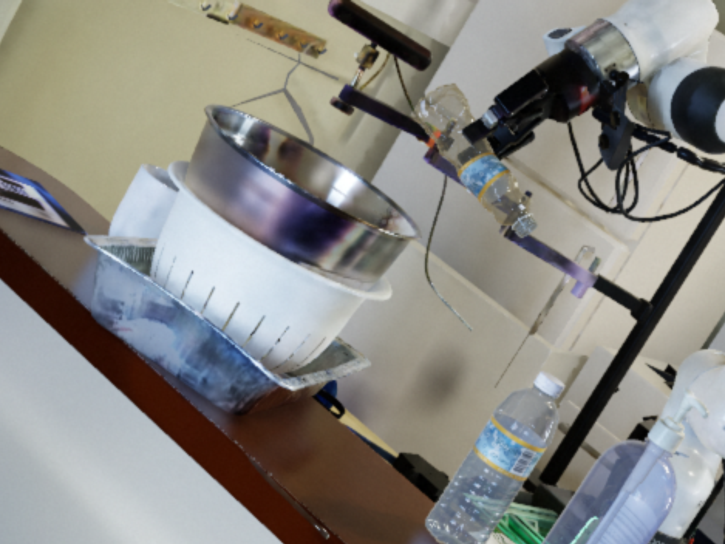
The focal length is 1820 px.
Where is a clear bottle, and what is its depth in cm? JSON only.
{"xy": [450, 115], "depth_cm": 206.2}
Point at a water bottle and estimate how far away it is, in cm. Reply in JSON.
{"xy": [456, 510], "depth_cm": 178.9}
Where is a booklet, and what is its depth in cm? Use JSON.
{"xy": [45, 210], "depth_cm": 206.8}
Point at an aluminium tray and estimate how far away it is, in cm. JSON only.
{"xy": [133, 297], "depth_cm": 179.9}
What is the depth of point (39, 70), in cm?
375.7
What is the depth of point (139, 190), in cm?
207.0
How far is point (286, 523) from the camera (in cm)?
168.6
